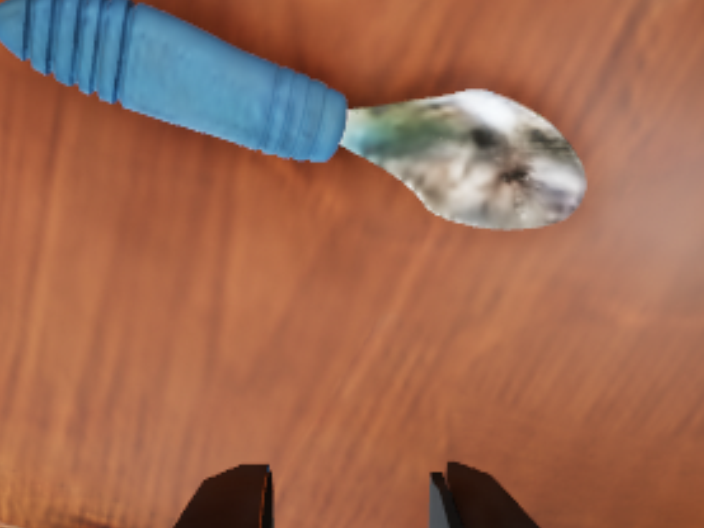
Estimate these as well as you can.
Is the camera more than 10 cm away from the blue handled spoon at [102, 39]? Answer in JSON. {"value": true}
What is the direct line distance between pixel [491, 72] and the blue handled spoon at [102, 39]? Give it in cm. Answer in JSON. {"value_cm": 8}
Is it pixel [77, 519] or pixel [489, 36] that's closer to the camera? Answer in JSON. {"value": "pixel [489, 36]"}
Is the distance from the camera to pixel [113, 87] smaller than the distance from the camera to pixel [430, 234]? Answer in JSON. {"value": true}
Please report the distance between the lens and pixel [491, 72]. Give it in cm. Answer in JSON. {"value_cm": 17}
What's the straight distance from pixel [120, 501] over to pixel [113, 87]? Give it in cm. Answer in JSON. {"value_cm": 14}
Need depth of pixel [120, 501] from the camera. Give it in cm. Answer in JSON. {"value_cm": 24}
